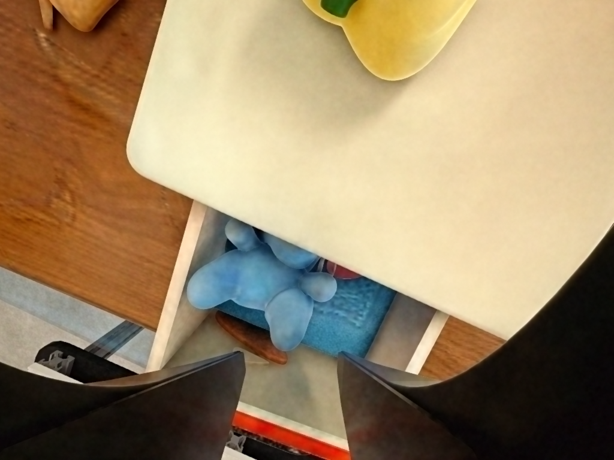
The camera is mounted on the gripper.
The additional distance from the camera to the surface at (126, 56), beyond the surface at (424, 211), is 93 mm.
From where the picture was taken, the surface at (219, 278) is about 105 mm away.
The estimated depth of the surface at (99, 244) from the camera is 200 mm.
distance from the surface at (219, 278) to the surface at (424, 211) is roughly 79 mm
